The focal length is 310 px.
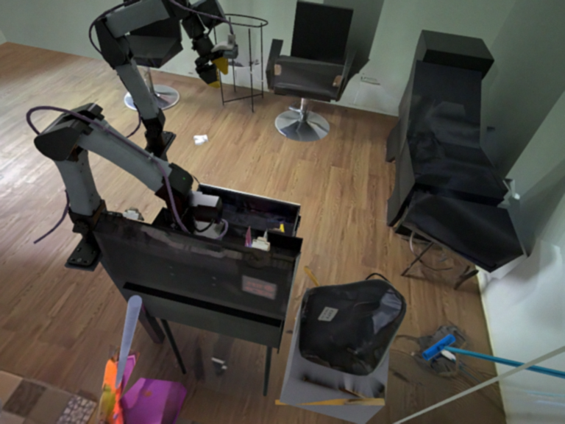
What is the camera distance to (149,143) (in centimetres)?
119.8

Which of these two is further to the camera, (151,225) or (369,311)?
(369,311)

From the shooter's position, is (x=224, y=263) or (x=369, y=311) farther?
(x=369, y=311)

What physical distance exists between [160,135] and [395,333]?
114.4 cm

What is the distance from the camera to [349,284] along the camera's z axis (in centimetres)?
124.4

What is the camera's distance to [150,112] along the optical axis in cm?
110.2

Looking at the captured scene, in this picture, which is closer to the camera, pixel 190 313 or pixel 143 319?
pixel 190 313

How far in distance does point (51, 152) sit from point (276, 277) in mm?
530

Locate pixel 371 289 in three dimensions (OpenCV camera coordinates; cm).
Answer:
(34.5, 30.0, 119.9)

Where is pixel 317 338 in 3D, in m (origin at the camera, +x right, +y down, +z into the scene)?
(0.120, 0.433, 1.065)

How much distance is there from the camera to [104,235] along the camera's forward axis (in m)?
0.67

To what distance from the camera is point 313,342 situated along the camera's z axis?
1.05 m

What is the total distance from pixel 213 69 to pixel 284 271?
68.2cm

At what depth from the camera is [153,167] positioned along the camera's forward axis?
0.68 metres

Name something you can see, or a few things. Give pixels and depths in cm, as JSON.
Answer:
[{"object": "blue mop", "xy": [445, 338], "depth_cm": 161.0}, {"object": "black bag", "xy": [361, 317], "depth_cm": 110.2}]

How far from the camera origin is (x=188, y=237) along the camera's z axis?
0.66 metres

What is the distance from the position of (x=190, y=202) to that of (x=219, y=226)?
139mm

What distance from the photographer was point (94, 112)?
634mm
